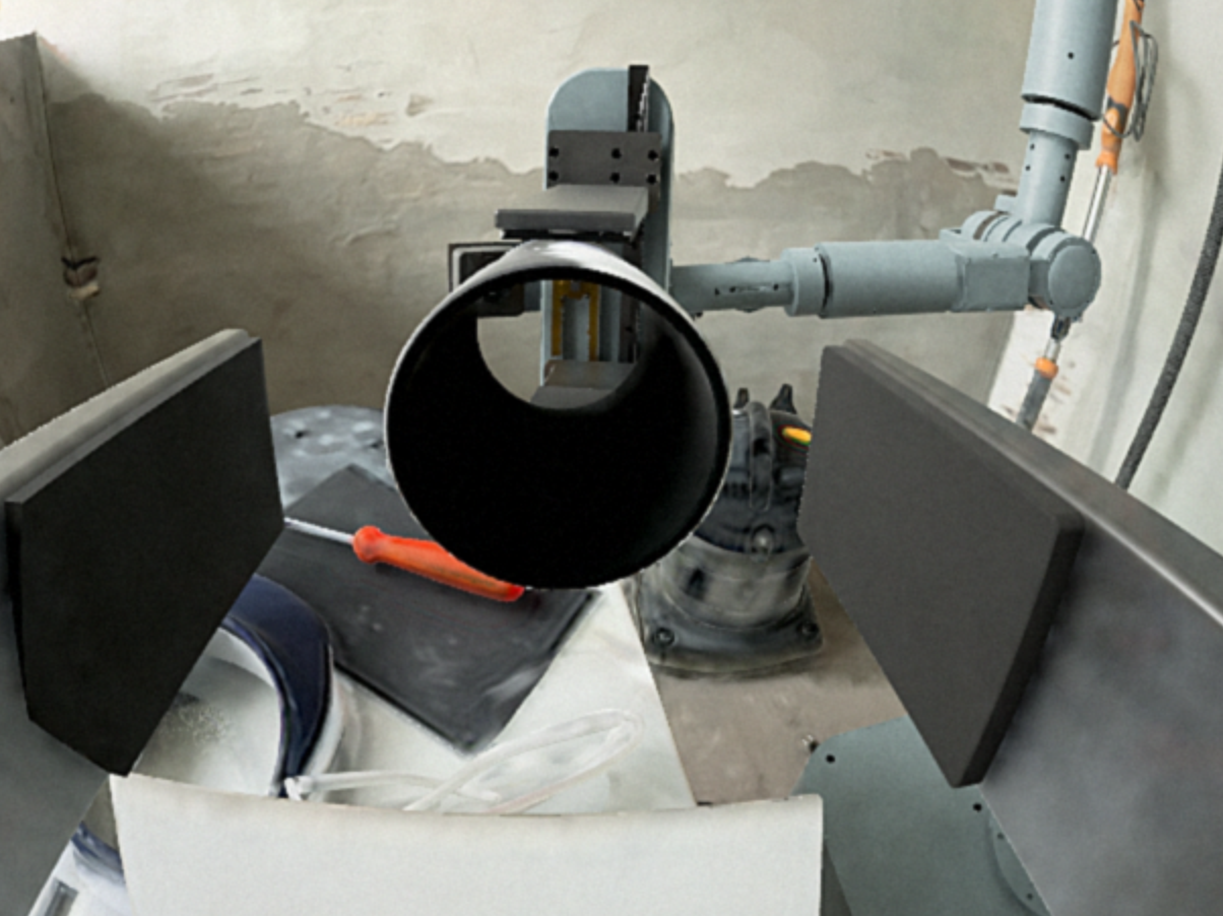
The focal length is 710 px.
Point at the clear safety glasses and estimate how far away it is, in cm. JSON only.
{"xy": [624, 722], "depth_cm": 31.9}
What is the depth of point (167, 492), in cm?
6.2
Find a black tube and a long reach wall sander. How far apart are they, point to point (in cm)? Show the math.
Black tube: pixel (628, 464), depth ≈ 13.9 cm
Long reach wall sander: pixel (1114, 118), depth ≈ 109.2 cm
Difference across the image ≈ 122.5 cm
Depth difference = 109.2 - 13.9 = 95.3 cm
Straight-line distance = sqrt(difference across the image^2 + depth difference^2) = sqrt(122.5^2 + 95.3^2) = 155.2 cm
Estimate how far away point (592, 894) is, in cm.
20.5
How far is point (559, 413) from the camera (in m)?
0.181
